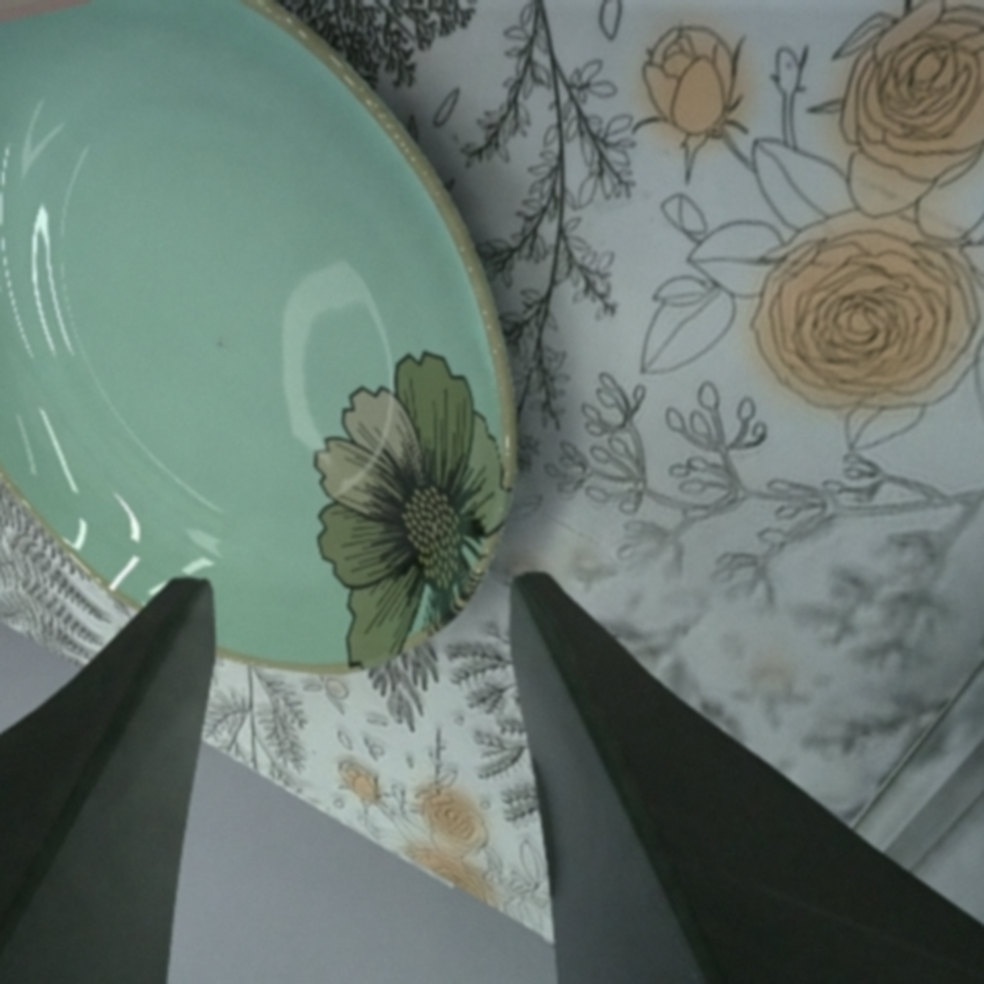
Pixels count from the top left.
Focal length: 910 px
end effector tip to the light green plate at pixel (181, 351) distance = 17 centimeters
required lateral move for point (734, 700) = right
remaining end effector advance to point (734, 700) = 11 centimeters
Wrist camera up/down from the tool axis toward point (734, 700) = down
